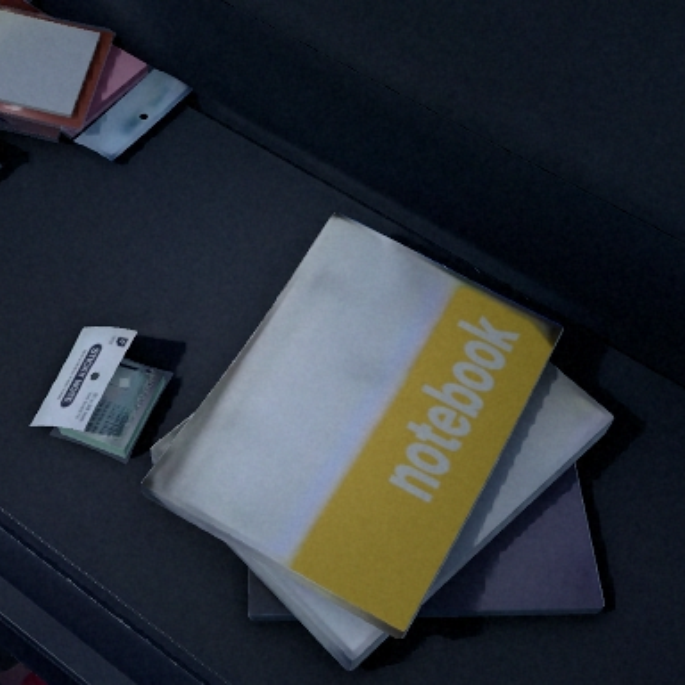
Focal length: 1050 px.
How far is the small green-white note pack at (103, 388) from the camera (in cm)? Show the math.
Real span ≈ 5.6 cm
Edge pixels: (62, 367), (151, 413)
Span in the image = √((151 − 62)² + (413 − 367)²) = 100 px
Distance = focal length × real span ÷ span in the image = 1050 × 5.6 ÷ 100 = 58.8 cm
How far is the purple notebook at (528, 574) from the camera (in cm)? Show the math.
Real span ≈ 5.1 cm
Edge pixels: (494, 537), (566, 615)
Span in the image = √((566 − 494)² + (615 − 537)²) = 106 px
Distance = focal length × real span ÷ span in the image = 1050 × 5.1 ÷ 106 = 50.5 cm
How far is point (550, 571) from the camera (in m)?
0.53
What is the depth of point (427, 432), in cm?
53.9
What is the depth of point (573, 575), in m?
0.53
